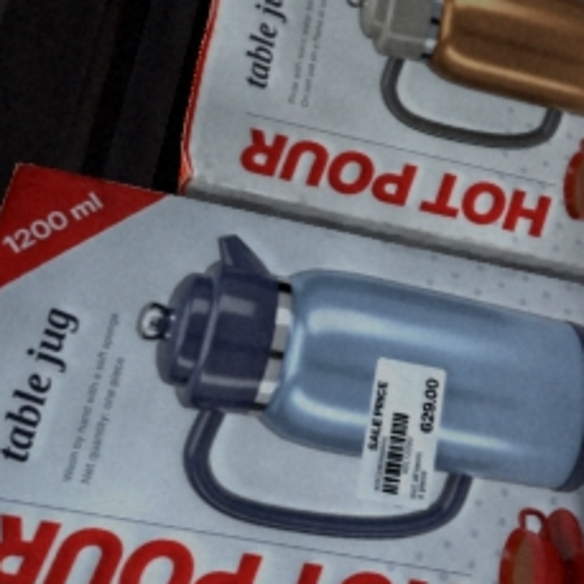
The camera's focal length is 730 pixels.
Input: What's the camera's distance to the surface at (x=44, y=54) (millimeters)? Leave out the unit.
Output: 430
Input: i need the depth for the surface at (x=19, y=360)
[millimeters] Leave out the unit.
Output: 246
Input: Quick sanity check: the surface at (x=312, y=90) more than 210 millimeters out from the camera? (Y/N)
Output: Y
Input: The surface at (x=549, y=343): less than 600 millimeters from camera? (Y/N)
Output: Y
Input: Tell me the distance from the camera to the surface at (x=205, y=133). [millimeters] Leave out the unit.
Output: 273
